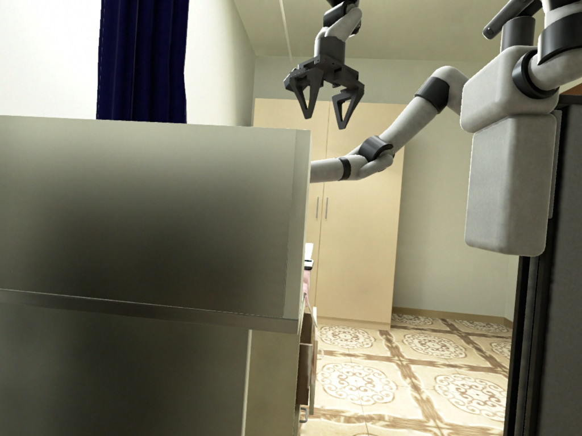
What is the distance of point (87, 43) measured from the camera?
100.8 centimetres

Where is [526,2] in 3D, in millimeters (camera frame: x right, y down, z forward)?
(477, -436, 645)

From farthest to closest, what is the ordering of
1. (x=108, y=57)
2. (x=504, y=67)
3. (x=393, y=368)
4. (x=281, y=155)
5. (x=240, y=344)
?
(x=393, y=368) > (x=504, y=67) > (x=108, y=57) > (x=240, y=344) > (x=281, y=155)

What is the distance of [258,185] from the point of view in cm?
42.9

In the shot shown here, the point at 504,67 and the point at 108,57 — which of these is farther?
the point at 504,67

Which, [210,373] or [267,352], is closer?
[210,373]

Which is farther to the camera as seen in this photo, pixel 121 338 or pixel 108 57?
pixel 108 57

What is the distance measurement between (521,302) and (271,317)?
2.095 ft

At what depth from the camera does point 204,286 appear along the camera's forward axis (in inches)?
17.25

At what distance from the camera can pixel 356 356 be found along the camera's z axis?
2161 mm

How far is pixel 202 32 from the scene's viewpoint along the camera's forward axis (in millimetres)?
1889

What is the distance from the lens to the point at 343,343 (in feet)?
7.756

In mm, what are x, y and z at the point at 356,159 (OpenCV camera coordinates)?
(176, -157, 861)

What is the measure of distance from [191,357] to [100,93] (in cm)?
46.2

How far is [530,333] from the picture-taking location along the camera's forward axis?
0.704m

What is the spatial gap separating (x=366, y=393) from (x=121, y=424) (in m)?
1.546

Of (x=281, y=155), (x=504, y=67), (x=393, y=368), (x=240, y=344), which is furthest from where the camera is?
(x=393, y=368)

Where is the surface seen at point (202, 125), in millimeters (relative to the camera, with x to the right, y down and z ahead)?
(-121, -126, 435)

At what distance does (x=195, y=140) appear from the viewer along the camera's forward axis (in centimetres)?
43.7

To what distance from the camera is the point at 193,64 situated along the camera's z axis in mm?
1804

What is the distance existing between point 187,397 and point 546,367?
0.711m

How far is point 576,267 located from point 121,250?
0.849 meters

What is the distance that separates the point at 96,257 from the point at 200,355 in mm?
204
